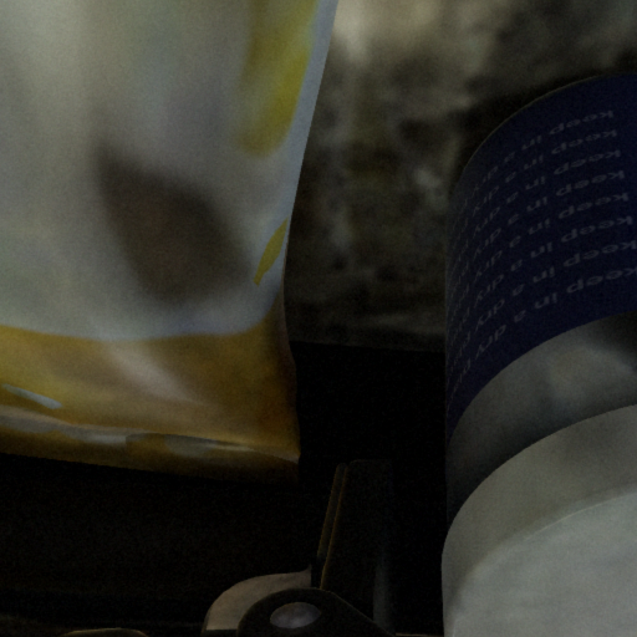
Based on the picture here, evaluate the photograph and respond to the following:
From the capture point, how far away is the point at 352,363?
0.729 feet

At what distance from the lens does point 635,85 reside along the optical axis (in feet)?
0.550

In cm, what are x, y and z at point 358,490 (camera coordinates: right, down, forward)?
(0.6, 2.2, 14.6)

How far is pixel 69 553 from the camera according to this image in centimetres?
18.7

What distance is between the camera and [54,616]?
18.2 cm

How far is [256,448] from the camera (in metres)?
0.189

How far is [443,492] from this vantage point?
200 millimetres

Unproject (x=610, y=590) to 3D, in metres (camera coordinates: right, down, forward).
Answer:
(0.034, 0.032, 0.129)

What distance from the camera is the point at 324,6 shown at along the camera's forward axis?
125 mm

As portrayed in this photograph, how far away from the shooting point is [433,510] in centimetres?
19.4

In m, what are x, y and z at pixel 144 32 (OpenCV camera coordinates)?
(-0.017, -0.029, 0.116)

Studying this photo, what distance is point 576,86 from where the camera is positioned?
172 millimetres
